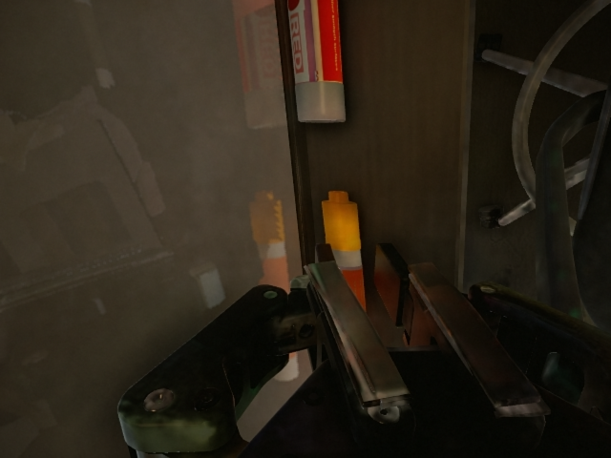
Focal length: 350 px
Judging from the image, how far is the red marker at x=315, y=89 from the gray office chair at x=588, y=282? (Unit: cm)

approx. 27.2 cm

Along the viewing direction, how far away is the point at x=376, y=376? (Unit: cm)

approx. 7.2 cm

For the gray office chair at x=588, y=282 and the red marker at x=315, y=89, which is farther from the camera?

the gray office chair

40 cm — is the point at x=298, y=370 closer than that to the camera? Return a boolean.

true

